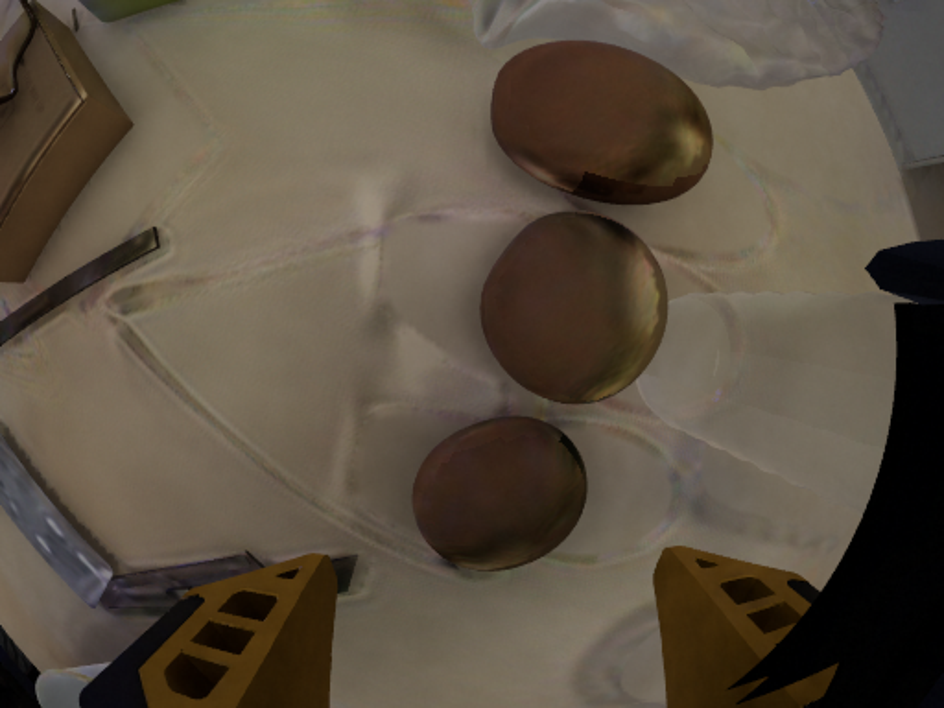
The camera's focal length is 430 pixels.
The gripper's remaining advance to be level with the long thin strip at (78, 286) is 6 centimeters.
In the end effector's own frame, reaching the brown ovoid at (511, 495) takes a move of 0 centimeters to the right, 0 centimeters up and 3 centimeters forward.
The approach depth from the fingertips to the spot at pixel (37, 312) is about 5 centimeters.
